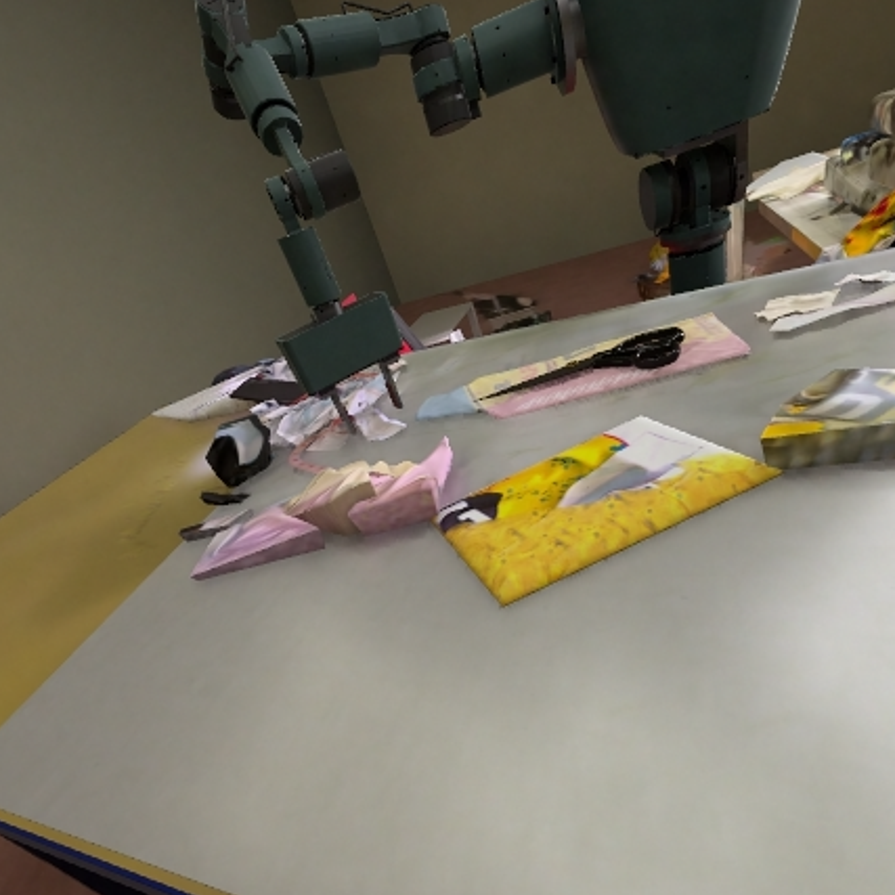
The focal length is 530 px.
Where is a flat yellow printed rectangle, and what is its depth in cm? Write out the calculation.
Location: (640, 472)
Edge pixels: (463, 561), (712, 443)
Size in pixels = √((712 − 463)² + (561 − 443)²) = 276 px
Physical size ≈ 25.2 cm
Distance = focal length × physical size / size in pixels = 530 × 25.2 / 276 = 48.4 cm
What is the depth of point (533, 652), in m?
0.376
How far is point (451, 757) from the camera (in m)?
0.332
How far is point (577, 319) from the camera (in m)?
0.904
